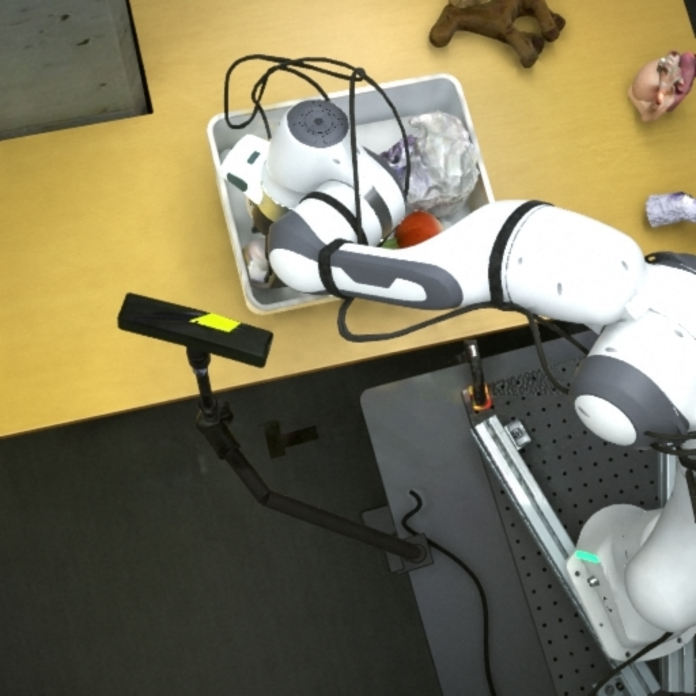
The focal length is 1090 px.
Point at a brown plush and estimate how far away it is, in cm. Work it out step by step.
Position in the image: (473, 12)
Opposite edges: (441, 12), (557, 39)
Span in the image = √((557 − 441)² + (39 − 12)²) = 119 px
True span ≈ 19.5 cm
Depth = focal length × true span / span in the image = 1090 × 19.5 / 119 = 178.6 cm
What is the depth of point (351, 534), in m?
1.503
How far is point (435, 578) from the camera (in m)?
1.617
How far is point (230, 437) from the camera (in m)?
1.491
